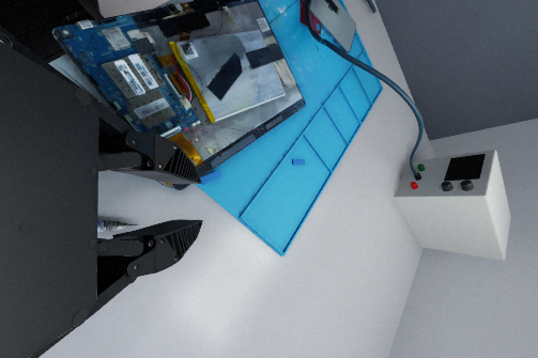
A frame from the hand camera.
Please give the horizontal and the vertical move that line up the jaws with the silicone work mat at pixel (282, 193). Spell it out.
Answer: Right three inches; up zero inches.
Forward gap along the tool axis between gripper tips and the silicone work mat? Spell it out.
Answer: Five inches.
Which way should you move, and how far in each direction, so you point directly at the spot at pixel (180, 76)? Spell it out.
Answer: Left one inch; up five inches.
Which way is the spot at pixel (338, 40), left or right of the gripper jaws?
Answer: Right.
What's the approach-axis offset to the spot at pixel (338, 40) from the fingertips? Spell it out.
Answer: Eight inches.
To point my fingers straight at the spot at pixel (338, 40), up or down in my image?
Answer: Up.
